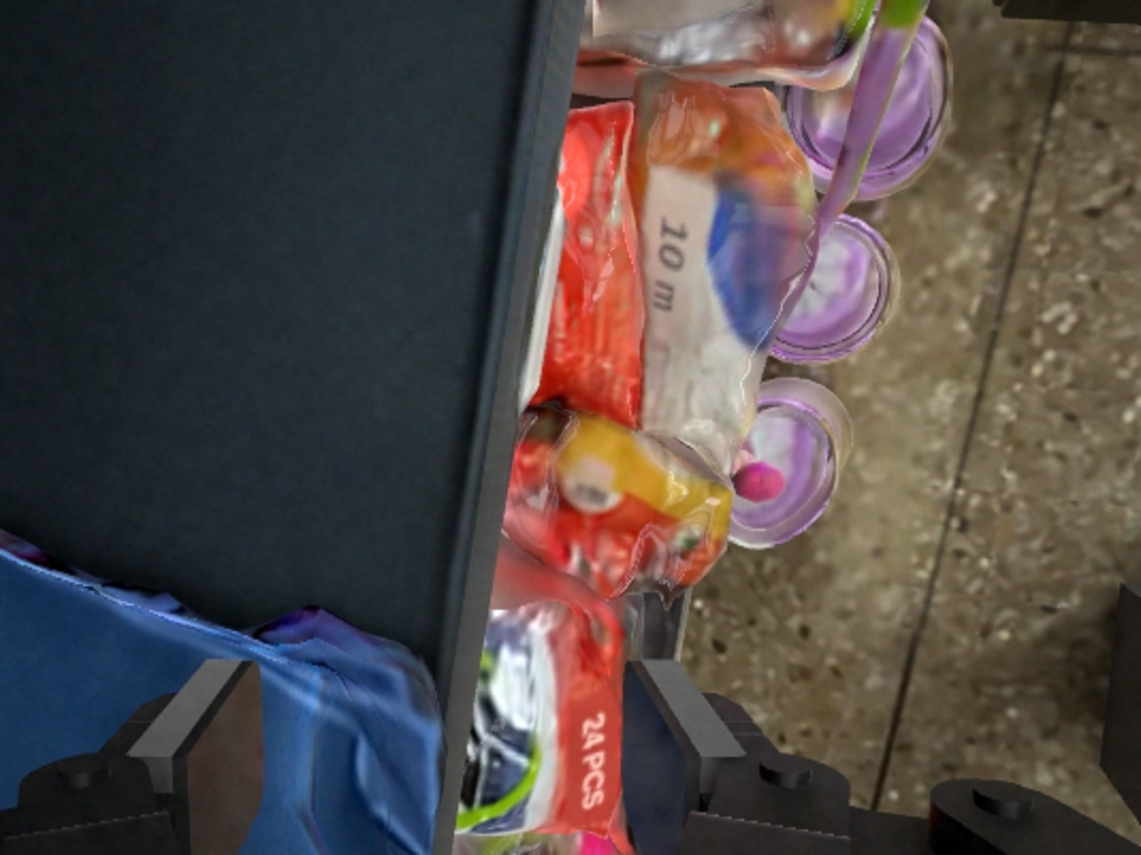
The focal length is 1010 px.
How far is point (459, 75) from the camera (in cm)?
30.5
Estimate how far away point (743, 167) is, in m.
0.573
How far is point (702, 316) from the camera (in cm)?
58.2
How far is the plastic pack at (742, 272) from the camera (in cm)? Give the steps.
Physical size ≈ 9.8 cm
Endpoints: (640, 277), (814, 270)
Size in pixels = √((814 - 640)² + (277 - 270)²) = 174 px
Depth = focal length × physical size / size in pixels = 1010 × 9.8 / 174 = 56.9 cm
